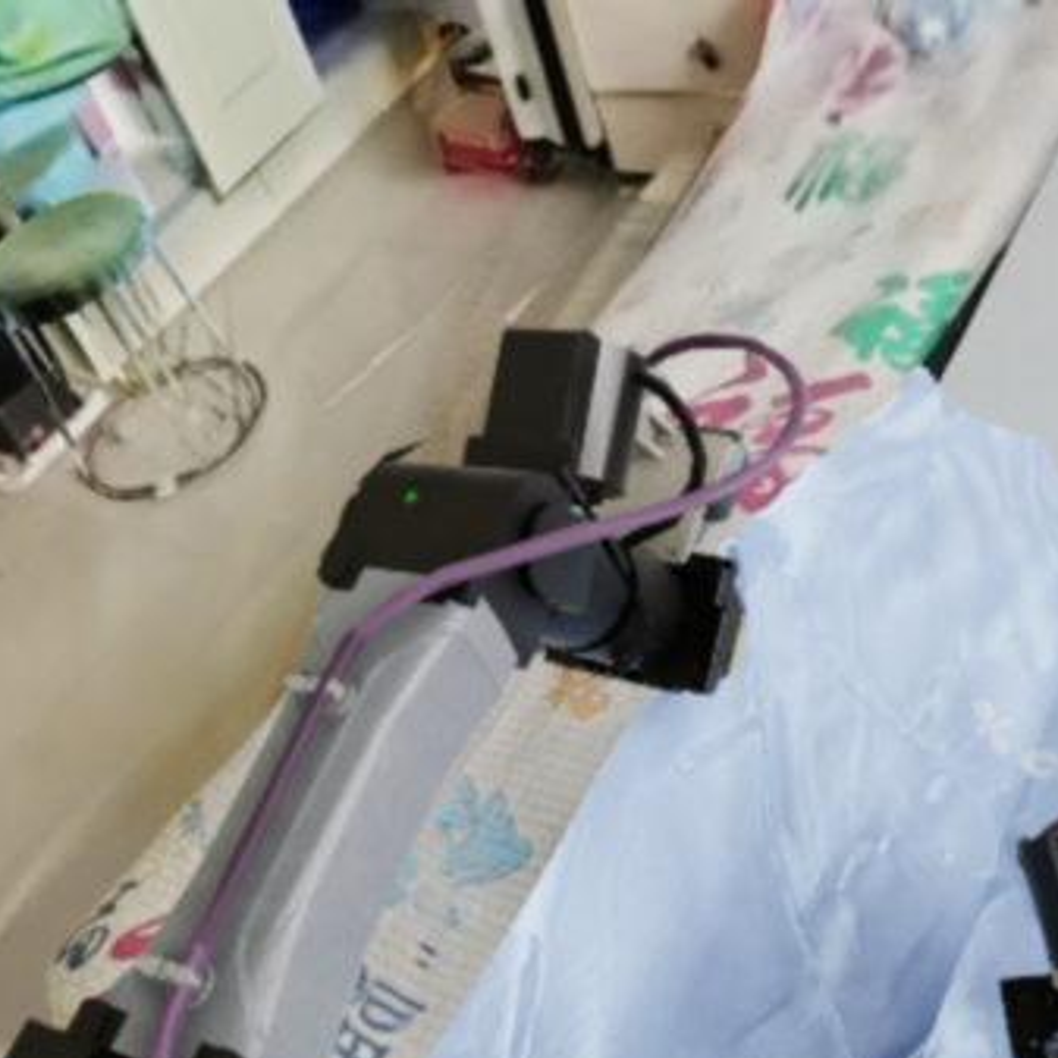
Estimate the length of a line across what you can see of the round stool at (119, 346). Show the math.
Physical size ≈ 29.8 cm
Endpoints: (41, 395), (194, 300)
Size in pixels = √((194 - 41)² + (395 - 300)²) = 180 px
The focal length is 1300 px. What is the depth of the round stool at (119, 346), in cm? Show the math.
Distance from the camera = focal length × physical size / size in pixels = 1300 × 29.8 / 180 = 215.2 cm
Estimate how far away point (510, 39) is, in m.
2.376
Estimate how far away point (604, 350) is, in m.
0.543
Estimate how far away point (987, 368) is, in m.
1.157
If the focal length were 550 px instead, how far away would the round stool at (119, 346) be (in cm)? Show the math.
Distance from the camera = focal length × physical size / size in pixels = 550 × 29.8 / 180 = 91.1 cm
